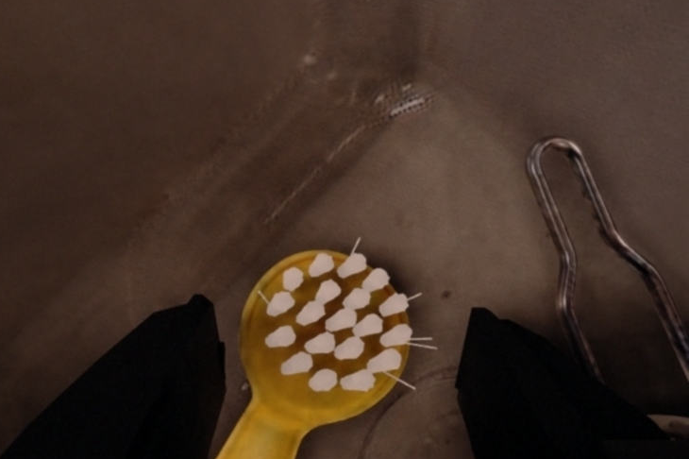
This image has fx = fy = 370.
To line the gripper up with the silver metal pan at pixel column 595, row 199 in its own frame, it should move 50 mm to the right and 29 mm up.
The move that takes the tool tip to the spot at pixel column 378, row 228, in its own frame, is 11 mm to the right, 11 mm up and 34 mm forward.
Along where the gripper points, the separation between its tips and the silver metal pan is 9 mm.
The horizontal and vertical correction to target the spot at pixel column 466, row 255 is 36 mm to the right and 5 mm up.
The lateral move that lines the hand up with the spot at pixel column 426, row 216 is 25 mm to the right.
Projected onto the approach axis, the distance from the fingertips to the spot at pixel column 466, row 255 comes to 30 mm.
